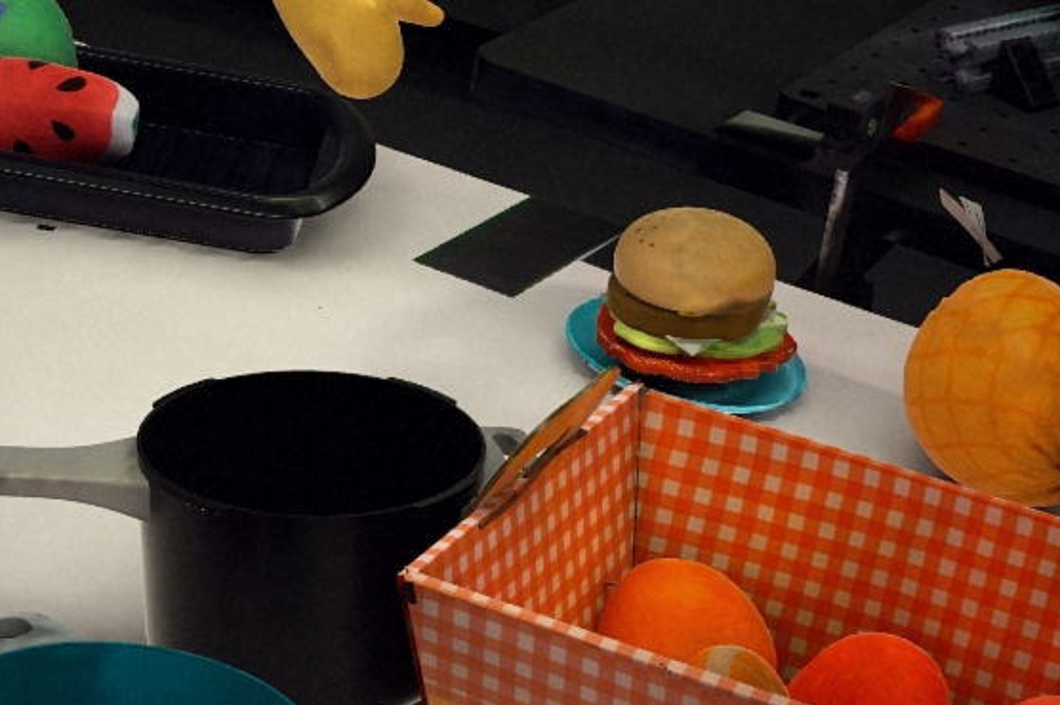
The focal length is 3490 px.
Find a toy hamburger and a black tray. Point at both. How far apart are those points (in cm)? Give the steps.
Toy hamburger: at (681, 305), depth ≈ 138.3 cm
Black tray: at (168, 168), depth ≈ 154.9 cm
Offset in the image plane ≈ 22.1 cm
Depth offset = 154.9 − 138.3 = 16.6 cm
Distance = √(offset in the image plane² + depth offset²) = √(22.1² + 16.6²) = 27.6 cm
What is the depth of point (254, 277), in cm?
146.2
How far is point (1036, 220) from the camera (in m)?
1.537
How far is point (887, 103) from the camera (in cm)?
153.6
